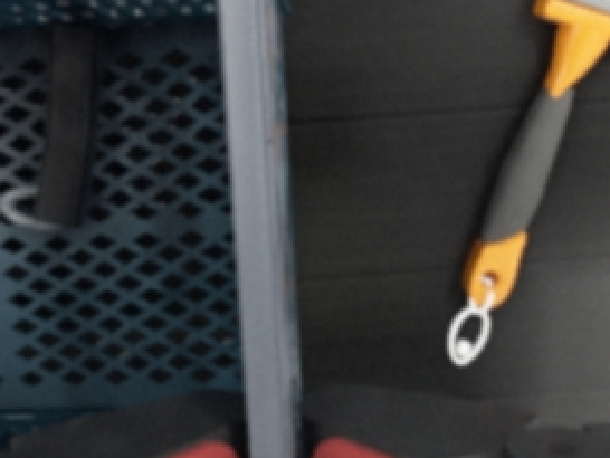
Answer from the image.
How far apart, point to point, are pixel (555, 447) and pixel (311, 436), in millimeters?
55
What's the distance to pixel (115, 349) from the camera position, in millimeters?
365
need distance pixel (472, 144) to the black bar seen at (72, 108)
Give it in millimeters.
183
am i right that pixel (342, 342) is further from camera than the black bar seen at (72, 108)
Write 1 for yes and 0 for no.
1
How much deeper does pixel (593, 358) sit in the image than pixel (555, 447), in millimeters?
241
Farther one, pixel (311, 436) or pixel (566, 320)?
pixel (566, 320)
Estimate the distance from the camera to pixel (472, 144). Give it in millimeters.
342
